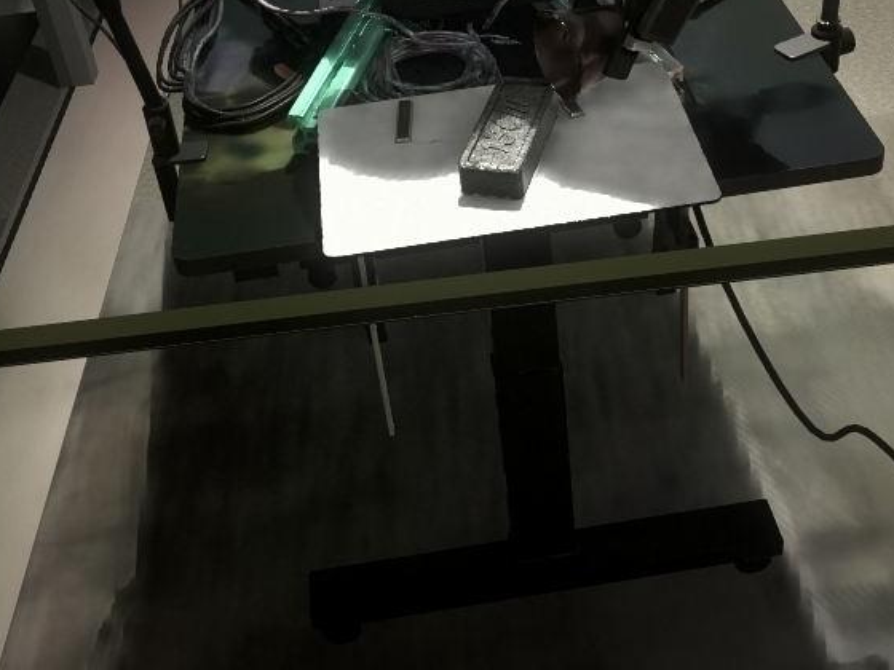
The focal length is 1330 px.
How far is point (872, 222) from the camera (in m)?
2.23
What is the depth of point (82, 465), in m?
1.97
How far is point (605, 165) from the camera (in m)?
1.03
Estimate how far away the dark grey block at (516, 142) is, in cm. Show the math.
True span ≈ 5.6 cm
Edge pixels: (475, 125), (542, 153)
Span in pixels = √((542 − 475)² + (153 − 125)²) = 73 px
Depth = focal length × true span / span in pixels = 1330 × 5.6 / 73 = 102.0 cm
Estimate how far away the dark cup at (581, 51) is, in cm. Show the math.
True span ≈ 6.4 cm
Edge pixels: (577, 8), (585, 92)
Span in pixels = √((585 − 577)² + (92 − 8)²) = 84 px
Depth = focal length × true span / span in pixels = 1330 × 6.4 / 84 = 101.3 cm
